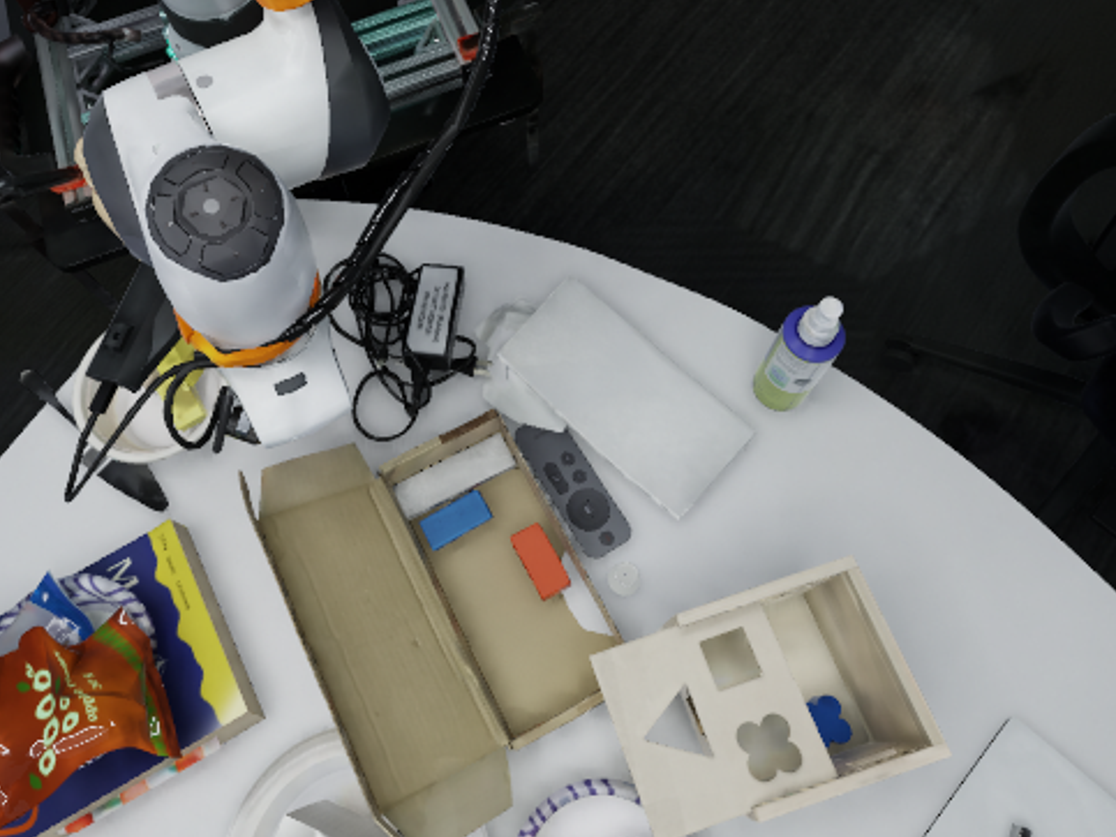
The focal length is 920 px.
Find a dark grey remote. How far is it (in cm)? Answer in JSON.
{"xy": [574, 489], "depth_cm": 85.1}
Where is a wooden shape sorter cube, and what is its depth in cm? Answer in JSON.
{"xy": [798, 623], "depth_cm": 78.5}
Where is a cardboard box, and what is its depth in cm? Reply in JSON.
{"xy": [352, 597], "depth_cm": 76.2}
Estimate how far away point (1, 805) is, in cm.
66.5
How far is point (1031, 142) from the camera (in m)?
1.82
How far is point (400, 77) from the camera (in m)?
1.03
